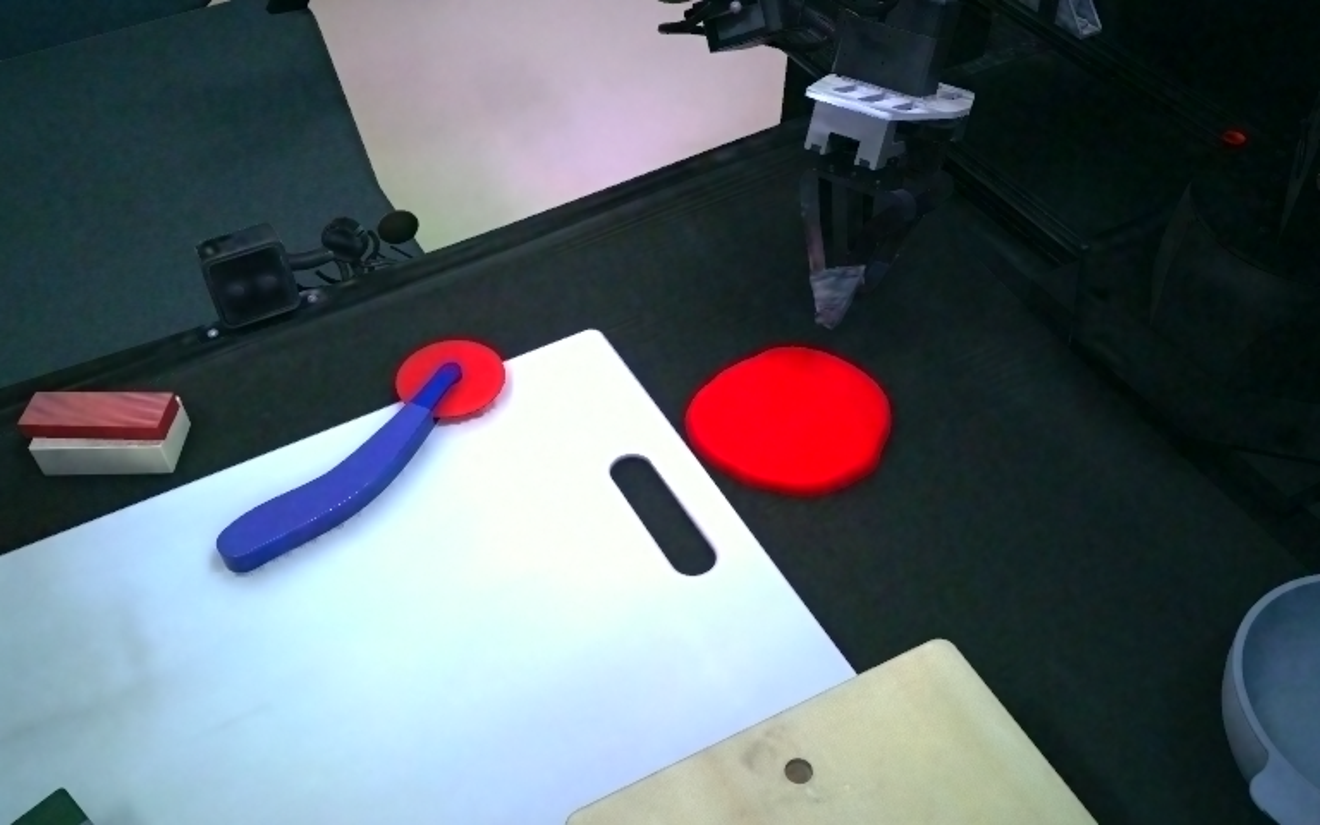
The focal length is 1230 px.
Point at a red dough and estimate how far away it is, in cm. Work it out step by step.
Location: (776, 396)
Edges: (693, 399), (886, 440)
Span in the image = √((886 - 693)² + (440 - 399)²) = 197 px
Real span ≈ 10.4 cm
Depth = focal length × real span / span in the image = 1230 × 10.4 / 197 = 64.9 cm
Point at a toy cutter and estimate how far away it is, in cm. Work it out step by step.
Location: (470, 373)
Edges: (226, 567), (487, 348)
Span in the image = √((487 - 226)² + (567 - 348)²) = 341 px
Real span ≈ 18.2 cm
Depth = focal length × real span / span in the image = 1230 × 18.2 / 341 = 65.6 cm
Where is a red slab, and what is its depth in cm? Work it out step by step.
Location: (97, 425)
Edges: (20, 415), (174, 415)
Span in the image = 174 - 20 = 154 px
Real span ≈ 7.8 cm
Depth = focal length × real span / span in the image = 1230 × 7.8 / 154 = 62.3 cm
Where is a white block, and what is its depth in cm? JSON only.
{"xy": [124, 454], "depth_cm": 63.3}
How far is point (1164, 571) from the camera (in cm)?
58.1
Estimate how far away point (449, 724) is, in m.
0.530
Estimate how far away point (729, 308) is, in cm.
72.0
